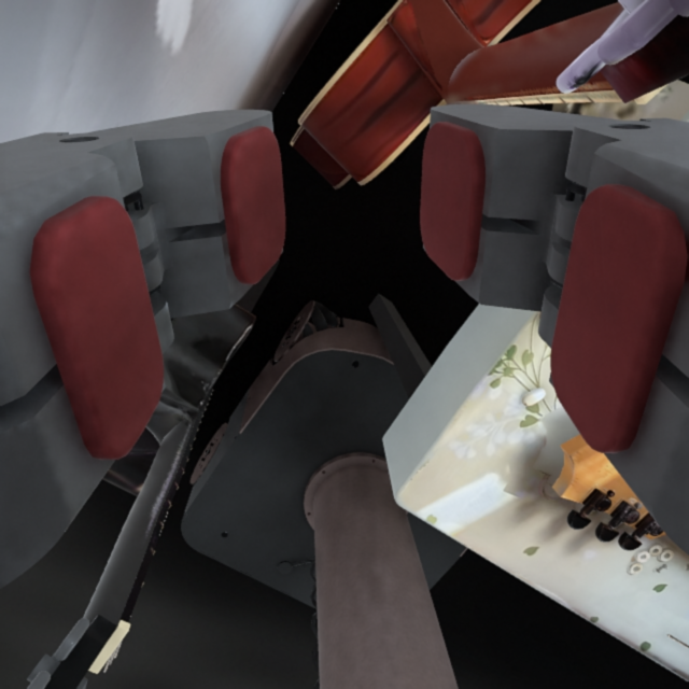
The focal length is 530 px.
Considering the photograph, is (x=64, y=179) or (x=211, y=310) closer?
(x=64, y=179)

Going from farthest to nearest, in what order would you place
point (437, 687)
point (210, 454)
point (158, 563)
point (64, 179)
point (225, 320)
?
point (158, 563), point (210, 454), point (225, 320), point (437, 687), point (64, 179)

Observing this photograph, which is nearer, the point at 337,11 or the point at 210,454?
the point at 337,11

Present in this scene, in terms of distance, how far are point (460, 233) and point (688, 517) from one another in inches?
2.68

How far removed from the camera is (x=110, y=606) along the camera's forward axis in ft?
1.109

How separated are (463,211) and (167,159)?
0.186 ft

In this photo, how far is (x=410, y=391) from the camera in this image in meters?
0.681

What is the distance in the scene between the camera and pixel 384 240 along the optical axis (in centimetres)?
105.5

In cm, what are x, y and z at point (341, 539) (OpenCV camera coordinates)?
(-0.4, 27.8, 75.7)

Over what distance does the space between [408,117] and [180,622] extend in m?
1.312

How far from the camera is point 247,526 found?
3.157ft

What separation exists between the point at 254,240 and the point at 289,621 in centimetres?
144.3

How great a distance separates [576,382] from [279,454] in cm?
88.0

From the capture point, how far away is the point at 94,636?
0.983 feet

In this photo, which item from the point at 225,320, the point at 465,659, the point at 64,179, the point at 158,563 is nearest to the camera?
the point at 64,179

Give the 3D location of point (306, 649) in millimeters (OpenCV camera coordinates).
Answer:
(-100, 797, 1388)

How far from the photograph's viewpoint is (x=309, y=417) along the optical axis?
0.900m

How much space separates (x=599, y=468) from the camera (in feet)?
1.449

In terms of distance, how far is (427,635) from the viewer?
0.609 m

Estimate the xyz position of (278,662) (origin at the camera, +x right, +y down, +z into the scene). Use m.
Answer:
(-0.174, 0.835, 1.395)

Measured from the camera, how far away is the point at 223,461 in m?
0.915

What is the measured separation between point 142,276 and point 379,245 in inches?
39.65

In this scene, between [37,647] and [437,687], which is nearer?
[437,687]
